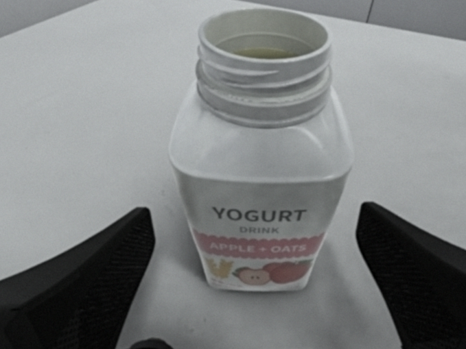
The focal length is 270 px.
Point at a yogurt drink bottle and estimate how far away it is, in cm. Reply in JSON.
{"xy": [253, 124], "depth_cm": 6.9}
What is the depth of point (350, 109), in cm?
25.9
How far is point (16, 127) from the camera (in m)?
0.22
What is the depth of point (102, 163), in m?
0.20
